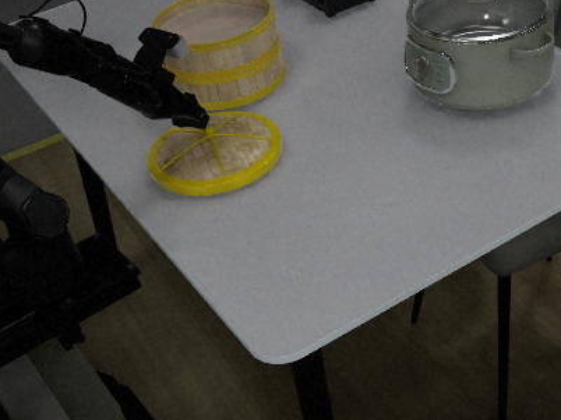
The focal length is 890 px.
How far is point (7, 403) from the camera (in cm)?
162.8
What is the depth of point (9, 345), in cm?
116.6
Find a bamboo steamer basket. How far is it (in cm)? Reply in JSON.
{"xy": [217, 53], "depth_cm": 146.8}
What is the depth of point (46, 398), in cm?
162.8
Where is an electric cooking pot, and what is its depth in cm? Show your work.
Position in the image: (445, 83)
Opposite edges: (405, 62), (553, 62)
Size in the image = 553 - 405 = 148 px
True size ~ 23.8 cm
Distance = focal length * true size / size in the image = 890 * 23.8 / 148 = 143.1 cm
